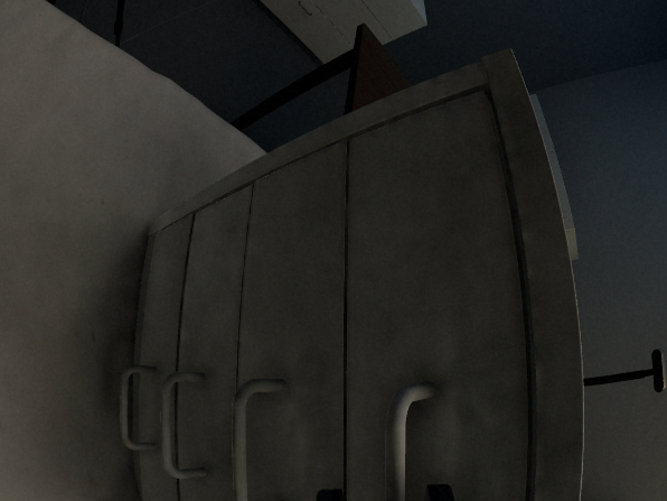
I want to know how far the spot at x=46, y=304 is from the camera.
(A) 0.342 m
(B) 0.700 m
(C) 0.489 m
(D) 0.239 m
D

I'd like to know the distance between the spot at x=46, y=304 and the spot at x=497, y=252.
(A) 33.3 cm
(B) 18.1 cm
A

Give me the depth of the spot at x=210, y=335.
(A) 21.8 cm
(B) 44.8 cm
A

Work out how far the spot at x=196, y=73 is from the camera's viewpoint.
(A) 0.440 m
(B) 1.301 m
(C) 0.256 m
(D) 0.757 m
B

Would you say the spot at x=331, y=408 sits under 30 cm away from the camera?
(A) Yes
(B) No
A

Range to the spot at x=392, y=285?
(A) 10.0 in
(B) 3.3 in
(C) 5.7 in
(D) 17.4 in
C

